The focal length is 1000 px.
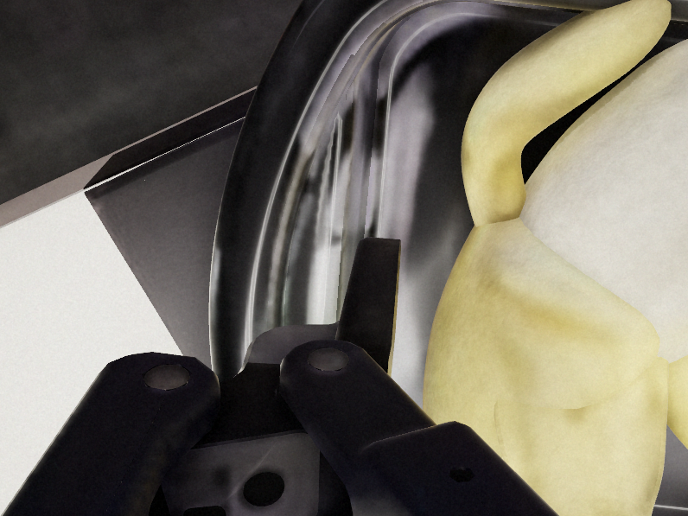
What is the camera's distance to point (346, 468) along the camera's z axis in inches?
4.16

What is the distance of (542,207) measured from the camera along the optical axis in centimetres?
17.4

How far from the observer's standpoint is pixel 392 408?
0.367 feet

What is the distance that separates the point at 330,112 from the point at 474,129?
0.026m

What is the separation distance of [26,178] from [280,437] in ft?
3.344

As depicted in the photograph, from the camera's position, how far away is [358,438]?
0.350 ft

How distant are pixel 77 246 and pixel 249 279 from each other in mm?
55

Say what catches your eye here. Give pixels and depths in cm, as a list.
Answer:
- plush banana (544, 274): 16.9 cm

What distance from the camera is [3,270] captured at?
0.231m

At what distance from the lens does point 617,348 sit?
0.554ft

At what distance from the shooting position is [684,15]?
16.3 cm

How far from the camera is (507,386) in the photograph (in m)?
0.175

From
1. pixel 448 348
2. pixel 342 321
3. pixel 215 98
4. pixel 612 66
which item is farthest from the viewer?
pixel 215 98

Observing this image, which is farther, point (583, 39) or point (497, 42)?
point (497, 42)

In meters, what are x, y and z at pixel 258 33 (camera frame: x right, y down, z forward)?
(-0.084, -0.220, 0.984)

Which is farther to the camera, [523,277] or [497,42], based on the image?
[497,42]

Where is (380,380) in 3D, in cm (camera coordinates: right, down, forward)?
(0.4, 1.4, 11.7)

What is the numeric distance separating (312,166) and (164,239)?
51 millimetres
